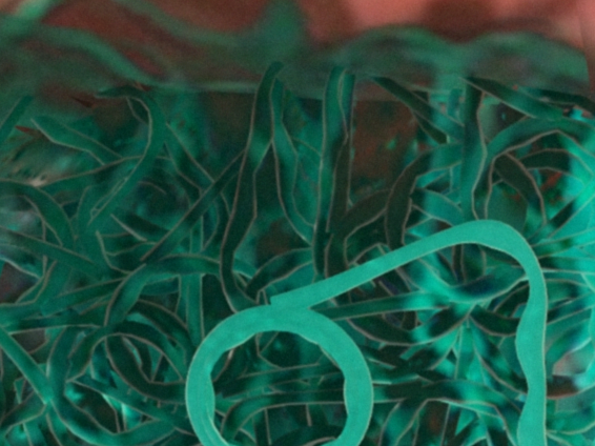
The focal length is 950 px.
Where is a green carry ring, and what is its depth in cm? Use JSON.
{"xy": [234, 327], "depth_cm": 16.4}
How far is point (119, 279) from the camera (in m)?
0.21
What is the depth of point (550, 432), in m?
0.20
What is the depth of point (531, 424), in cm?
16.5
